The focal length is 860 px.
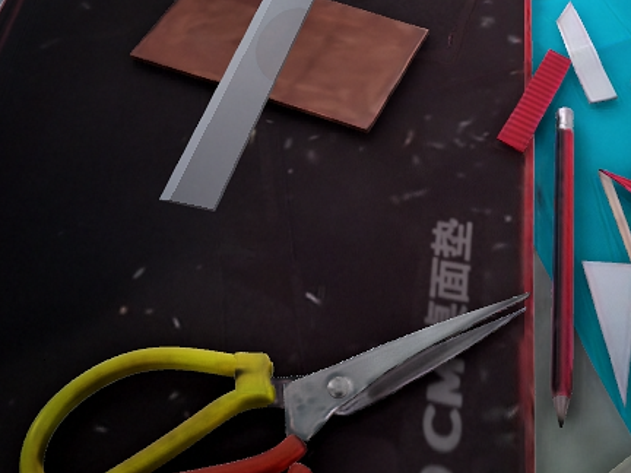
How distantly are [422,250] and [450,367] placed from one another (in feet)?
0.181

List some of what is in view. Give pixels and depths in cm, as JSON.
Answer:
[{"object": "scissors", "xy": [370, 371], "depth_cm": 33.2}]

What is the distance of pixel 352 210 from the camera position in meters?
0.385

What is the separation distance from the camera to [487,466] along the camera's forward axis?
31.3cm

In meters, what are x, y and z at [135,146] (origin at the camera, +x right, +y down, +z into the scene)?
(-0.088, -0.044, 0.422)

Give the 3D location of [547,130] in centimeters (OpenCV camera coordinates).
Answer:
(10.8, -4.9, 39.9)

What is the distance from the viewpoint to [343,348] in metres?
0.348

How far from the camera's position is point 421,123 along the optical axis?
1.332 ft

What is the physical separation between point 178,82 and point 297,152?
8.1 cm

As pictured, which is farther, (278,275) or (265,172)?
(265,172)

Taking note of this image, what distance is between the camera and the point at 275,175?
40.2 centimetres

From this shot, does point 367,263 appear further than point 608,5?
No

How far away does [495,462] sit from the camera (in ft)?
1.028

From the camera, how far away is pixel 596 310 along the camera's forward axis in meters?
0.341

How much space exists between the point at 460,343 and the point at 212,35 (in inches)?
8.53

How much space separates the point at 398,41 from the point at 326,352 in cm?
17.1

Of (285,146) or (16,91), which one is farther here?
(16,91)

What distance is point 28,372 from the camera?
35.8cm
